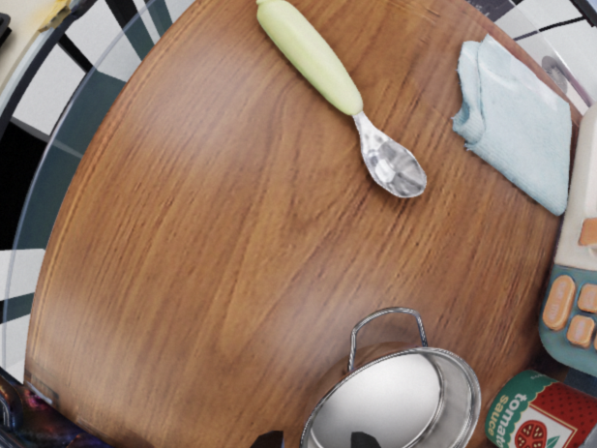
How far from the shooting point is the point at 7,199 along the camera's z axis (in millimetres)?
265

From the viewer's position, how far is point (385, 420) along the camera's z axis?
0.140 meters

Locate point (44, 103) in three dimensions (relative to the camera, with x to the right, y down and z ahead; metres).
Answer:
(-0.937, -0.455, 0.746)

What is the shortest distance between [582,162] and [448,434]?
0.231 m

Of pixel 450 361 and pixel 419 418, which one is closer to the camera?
pixel 450 361

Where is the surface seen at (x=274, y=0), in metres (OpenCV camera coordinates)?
(-0.017, -0.127, 0.135)

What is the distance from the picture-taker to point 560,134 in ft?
0.531

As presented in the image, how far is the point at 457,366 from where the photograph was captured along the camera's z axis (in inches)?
4.70

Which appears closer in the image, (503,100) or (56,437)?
(56,437)

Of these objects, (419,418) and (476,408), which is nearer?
(476,408)

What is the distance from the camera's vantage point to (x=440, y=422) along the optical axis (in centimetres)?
13.8

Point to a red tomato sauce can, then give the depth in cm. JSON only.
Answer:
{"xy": [520, 409], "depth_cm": 12.5}

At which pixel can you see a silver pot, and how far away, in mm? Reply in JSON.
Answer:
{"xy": [357, 394], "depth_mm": 139}

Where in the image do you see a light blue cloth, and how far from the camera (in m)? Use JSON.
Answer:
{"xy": [529, 141], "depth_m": 0.155}

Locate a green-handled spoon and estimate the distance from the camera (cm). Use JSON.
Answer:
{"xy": [335, 79], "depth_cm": 13.5}

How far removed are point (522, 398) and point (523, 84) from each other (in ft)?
0.742

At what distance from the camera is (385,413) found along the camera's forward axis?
14.0cm

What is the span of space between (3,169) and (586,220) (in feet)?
2.051

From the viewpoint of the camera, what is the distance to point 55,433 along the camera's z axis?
0.101m

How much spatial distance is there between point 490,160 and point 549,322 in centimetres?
11.7

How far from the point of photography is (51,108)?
749mm
